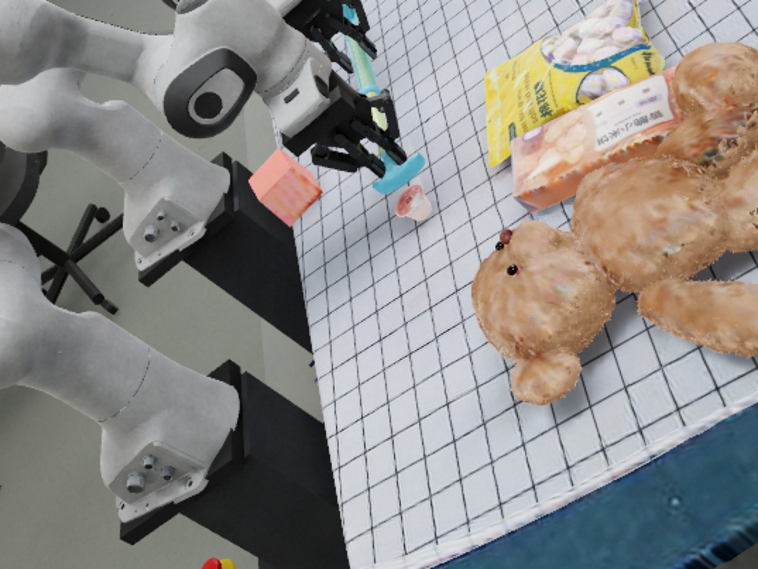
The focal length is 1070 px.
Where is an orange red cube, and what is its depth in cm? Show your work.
Location: (273, 188)
Edge pixels: (262, 165), (307, 207)
Apparent size = √((307 − 262)² + (207 − 165)²) = 62 px
Actual size ≈ 9.5 cm
Depth = focal length × actual size ÷ apparent size = 1070 × 9.5 ÷ 62 = 164.0 cm
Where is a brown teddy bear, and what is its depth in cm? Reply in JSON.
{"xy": [731, 191], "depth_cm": 96.3}
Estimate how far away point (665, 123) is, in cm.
109.9
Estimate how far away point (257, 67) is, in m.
1.205
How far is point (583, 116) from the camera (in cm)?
118.8
